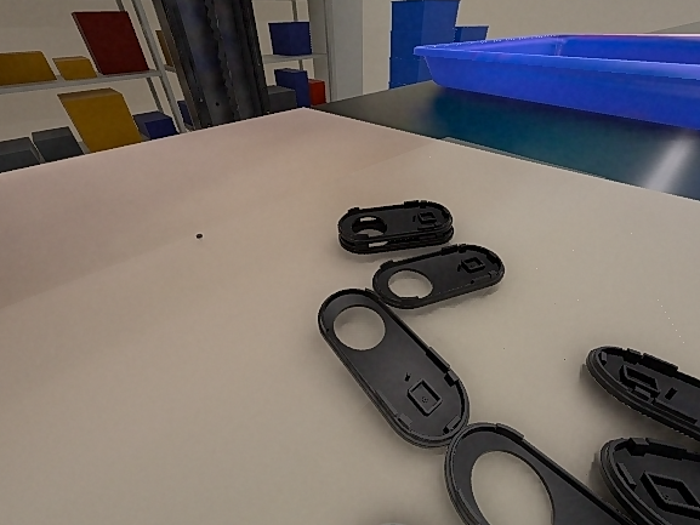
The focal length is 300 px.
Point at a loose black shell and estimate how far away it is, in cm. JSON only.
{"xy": [448, 274], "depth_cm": 7.1}
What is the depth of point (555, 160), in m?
0.134
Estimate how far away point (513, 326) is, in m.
0.062
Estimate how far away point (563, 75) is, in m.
0.187
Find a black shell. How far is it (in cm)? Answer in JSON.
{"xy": [604, 519], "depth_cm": 3.7}
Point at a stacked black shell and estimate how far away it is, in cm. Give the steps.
Location: (408, 221)
Endpoints: (338, 228), (451, 214)
Size in the image = sqrt((451 - 338)^2 + (228 - 214)^2) = 114 px
Actual size ≈ 3.2 cm
Depth = focal length * actual size / size in the image = 300 * 3.2 / 114 = 8.4 cm
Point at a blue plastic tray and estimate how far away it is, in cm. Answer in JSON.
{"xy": [636, 85], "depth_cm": 16.3}
